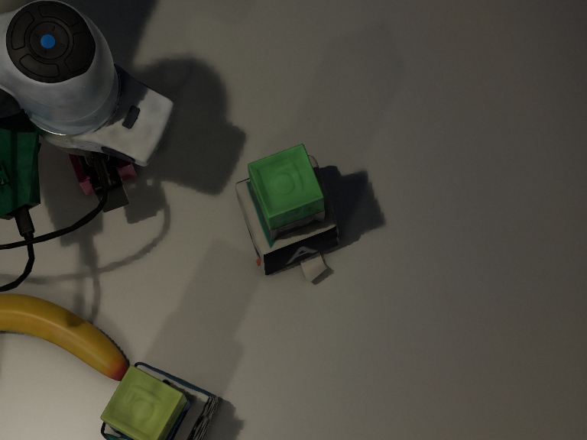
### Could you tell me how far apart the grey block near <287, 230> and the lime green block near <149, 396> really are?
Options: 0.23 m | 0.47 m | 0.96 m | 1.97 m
0.23 m

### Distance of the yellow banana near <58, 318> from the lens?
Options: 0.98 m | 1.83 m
1.83 m

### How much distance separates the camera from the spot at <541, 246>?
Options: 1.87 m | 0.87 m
1.87 m

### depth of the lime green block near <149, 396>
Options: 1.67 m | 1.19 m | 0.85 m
1.67 m

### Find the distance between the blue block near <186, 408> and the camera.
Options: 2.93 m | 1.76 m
1.76 m

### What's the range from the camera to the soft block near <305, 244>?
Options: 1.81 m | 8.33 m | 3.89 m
1.81 m

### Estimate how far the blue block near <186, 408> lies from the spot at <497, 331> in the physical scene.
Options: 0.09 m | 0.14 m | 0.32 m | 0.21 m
0.32 m

